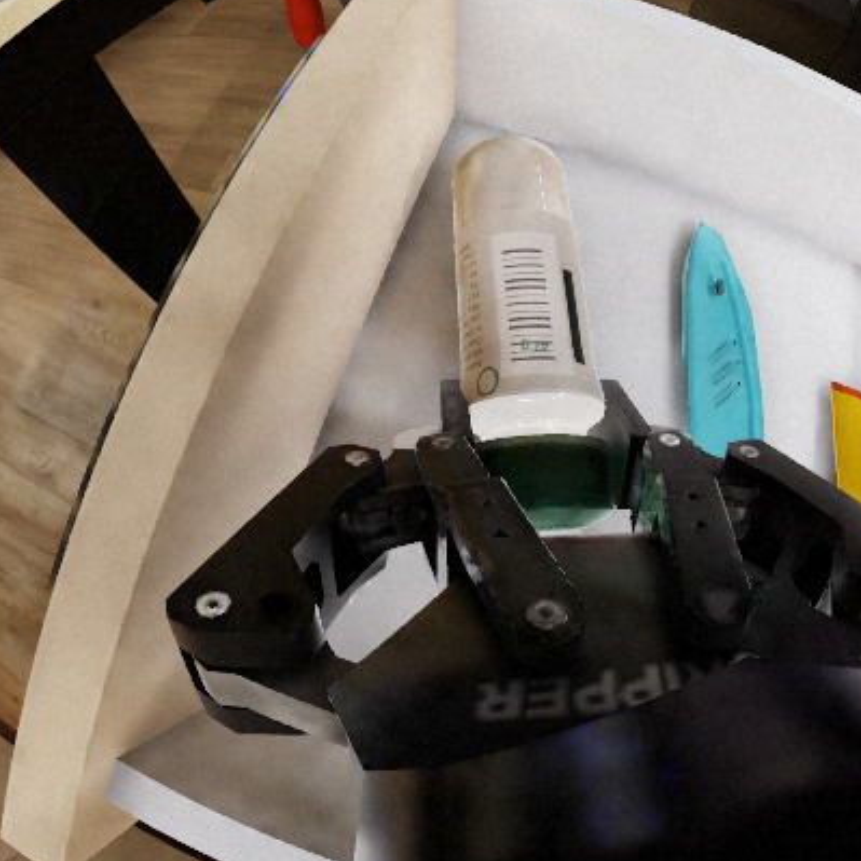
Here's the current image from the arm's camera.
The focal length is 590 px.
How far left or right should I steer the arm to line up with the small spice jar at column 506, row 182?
Just about 0.3 inches left.

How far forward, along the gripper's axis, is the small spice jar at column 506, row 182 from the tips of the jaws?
About 0.6 inches, forward only.

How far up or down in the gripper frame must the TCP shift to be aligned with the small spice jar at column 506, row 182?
Move 2.5 inches up.

